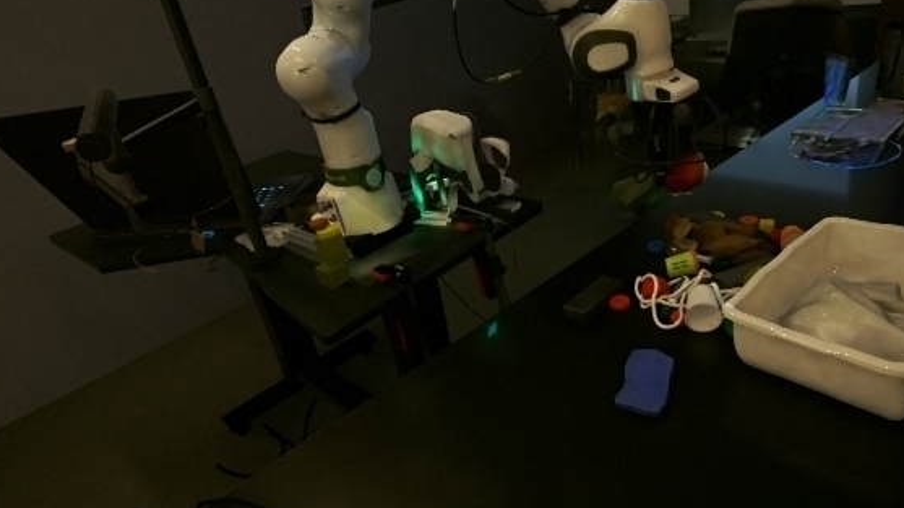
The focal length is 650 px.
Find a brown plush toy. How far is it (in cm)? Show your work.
Pixel: (711, 237)
Edge pixels: (665, 233), (773, 247)
Size in pixels = √((773 − 665)² + (247 − 233)²) = 109 px
Actual size ≈ 20.5 cm
Distance from the camera = focal length × actual size ÷ size in pixels = 650 × 20.5 ÷ 109 = 122.2 cm
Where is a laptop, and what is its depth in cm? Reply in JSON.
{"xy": [841, 68], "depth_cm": 182.0}
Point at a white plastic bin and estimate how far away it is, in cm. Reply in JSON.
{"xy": [839, 372], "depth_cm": 83.2}
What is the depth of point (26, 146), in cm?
153.1
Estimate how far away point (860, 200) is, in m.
1.357
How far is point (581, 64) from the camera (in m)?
1.124
